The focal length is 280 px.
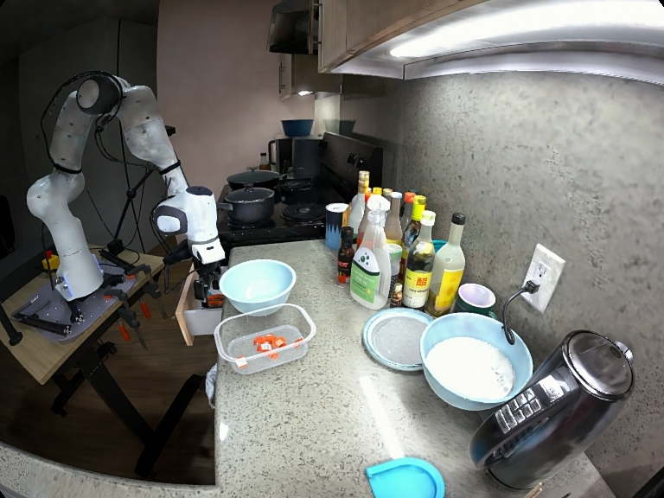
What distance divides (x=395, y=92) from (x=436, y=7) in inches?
29.23

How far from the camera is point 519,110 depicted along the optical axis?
0.422m

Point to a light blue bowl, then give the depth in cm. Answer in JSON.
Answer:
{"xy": [435, 336], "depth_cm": 51.0}

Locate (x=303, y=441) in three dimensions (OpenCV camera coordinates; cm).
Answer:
(-4.6, 30.6, 37.7)

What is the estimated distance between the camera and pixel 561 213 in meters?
0.374

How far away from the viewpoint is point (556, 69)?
30.7cm

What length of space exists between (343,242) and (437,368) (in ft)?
1.285

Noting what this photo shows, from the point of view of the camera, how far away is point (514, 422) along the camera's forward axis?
0.210m

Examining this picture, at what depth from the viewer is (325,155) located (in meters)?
1.461

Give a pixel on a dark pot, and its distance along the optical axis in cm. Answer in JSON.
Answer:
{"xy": [241, 210], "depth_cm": 98.0}

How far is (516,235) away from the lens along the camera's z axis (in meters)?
0.489

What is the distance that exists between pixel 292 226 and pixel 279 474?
0.806 m

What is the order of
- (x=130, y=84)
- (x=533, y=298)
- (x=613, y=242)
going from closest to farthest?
(x=613, y=242) → (x=533, y=298) → (x=130, y=84)

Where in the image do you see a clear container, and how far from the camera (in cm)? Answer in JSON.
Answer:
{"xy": [252, 323], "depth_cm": 58.1}

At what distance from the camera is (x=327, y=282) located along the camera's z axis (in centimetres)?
79.0

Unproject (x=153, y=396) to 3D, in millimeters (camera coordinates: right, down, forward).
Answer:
(-998, 824, 1213)

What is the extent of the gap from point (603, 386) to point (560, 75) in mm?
471

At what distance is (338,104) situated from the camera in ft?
5.170

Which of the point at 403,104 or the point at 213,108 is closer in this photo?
the point at 403,104

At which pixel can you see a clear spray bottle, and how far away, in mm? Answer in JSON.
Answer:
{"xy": [377, 267], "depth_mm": 627}

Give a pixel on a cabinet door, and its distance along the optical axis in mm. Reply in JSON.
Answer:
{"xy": [328, 11], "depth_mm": 573}

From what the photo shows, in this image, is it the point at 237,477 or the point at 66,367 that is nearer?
the point at 237,477
